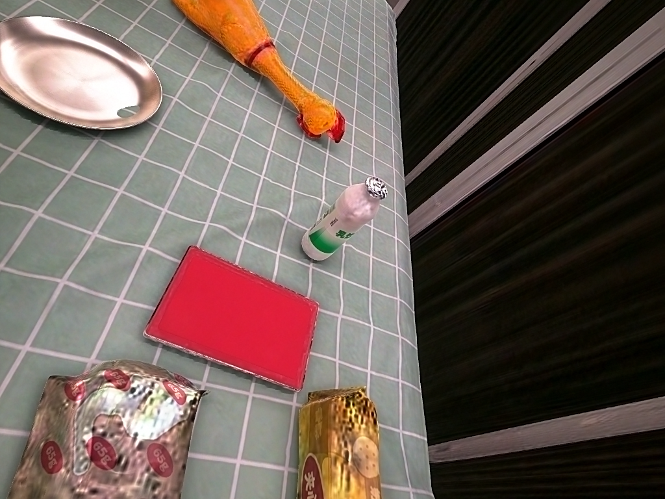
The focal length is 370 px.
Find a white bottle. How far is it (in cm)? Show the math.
Position in the image: (340, 213)
Endpoints: (326, 210), (352, 235)
Apparent span = √((352 - 326)² + (235 - 210)²) = 36 px
Real span ≈ 3.5 cm
Distance = focal length × real span / apparent span = 370 × 3.5 / 36 = 36.0 cm
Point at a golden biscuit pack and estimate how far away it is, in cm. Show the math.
Position in the image: (331, 435)
Endpoints: (298, 442), (379, 442)
Apparent span = 379 - 298 = 81 px
Real span ≈ 6.3 cm
Distance = focal length × real span / apparent span = 370 × 6.3 / 81 = 28.8 cm
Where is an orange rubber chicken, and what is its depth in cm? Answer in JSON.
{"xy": [217, 15], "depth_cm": 45.6}
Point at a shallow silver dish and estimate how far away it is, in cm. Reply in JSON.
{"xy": [62, 67], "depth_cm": 35.1}
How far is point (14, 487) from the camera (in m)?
0.197
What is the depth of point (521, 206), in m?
0.634
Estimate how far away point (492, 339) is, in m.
0.742
